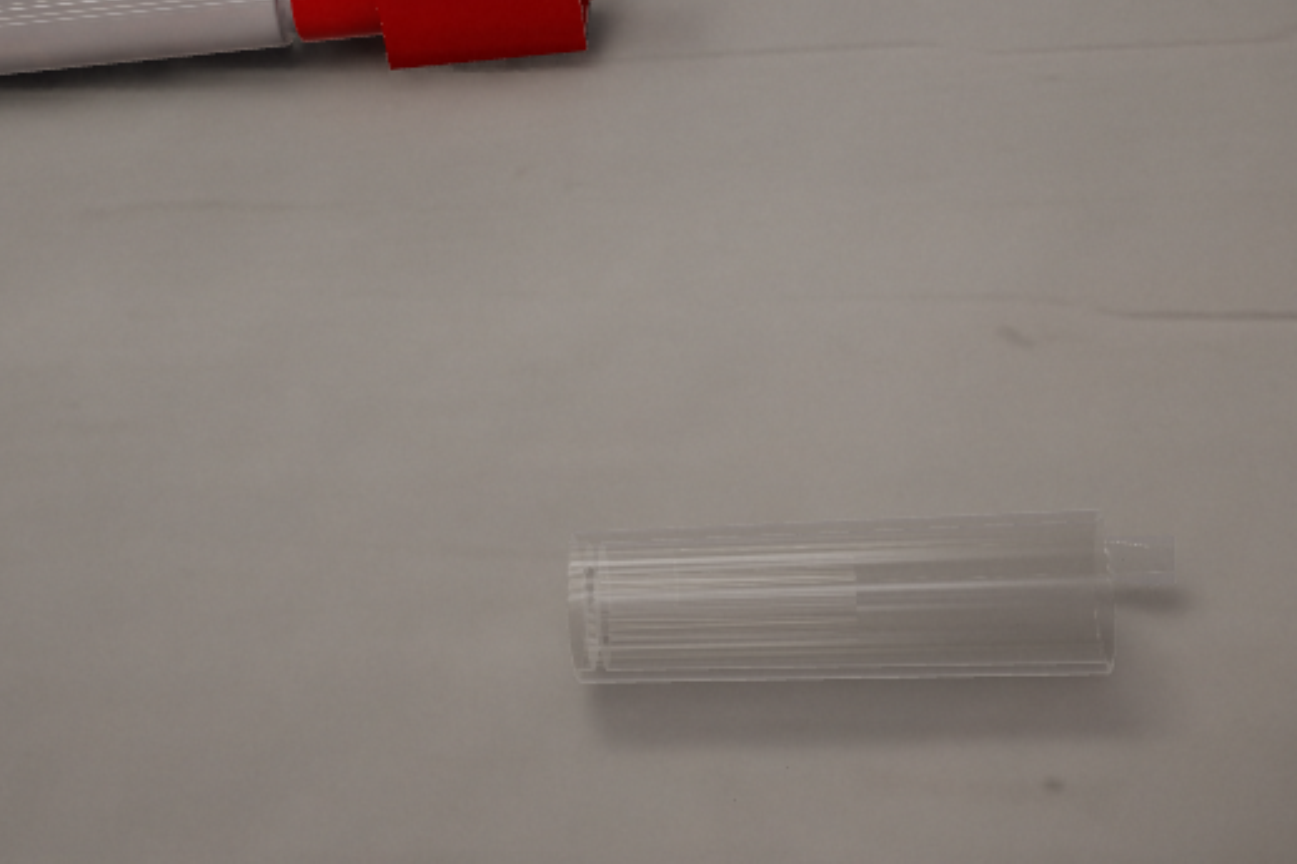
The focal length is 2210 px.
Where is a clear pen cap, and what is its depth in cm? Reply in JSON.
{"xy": [892, 607], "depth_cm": 16.0}
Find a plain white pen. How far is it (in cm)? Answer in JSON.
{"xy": [93, 21], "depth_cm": 25.9}
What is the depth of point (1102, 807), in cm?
15.5
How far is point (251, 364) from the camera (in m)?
0.213
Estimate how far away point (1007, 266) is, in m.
0.209
